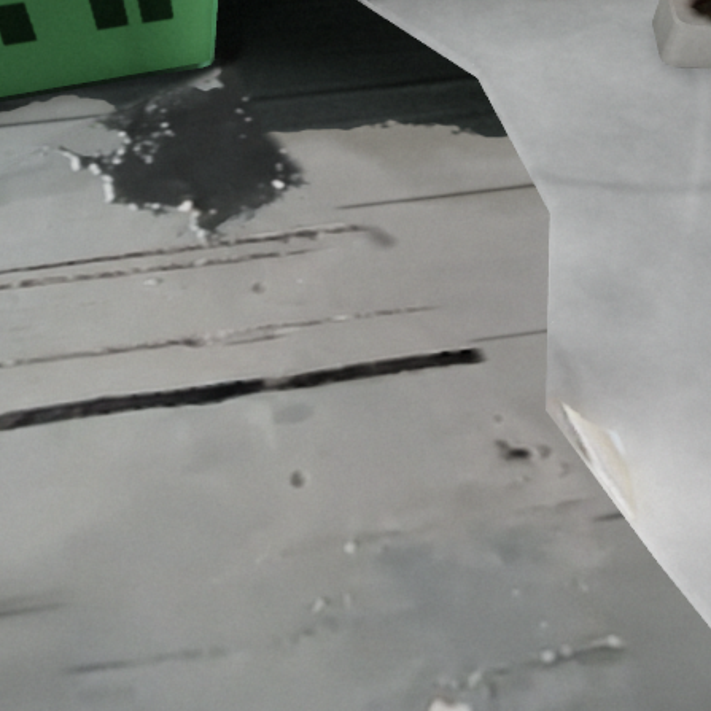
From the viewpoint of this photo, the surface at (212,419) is 34 centimeters away.
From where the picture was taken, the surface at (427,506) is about 31 centimeters away.
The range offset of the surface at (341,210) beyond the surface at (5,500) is 10 centimeters.
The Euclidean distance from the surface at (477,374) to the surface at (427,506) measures 7 centimeters.
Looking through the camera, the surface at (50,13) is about 43 centimeters away.
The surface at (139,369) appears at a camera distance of 35 centimeters.
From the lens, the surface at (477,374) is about 35 centimeters away.
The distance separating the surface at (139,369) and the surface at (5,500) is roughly 8 centimeters.
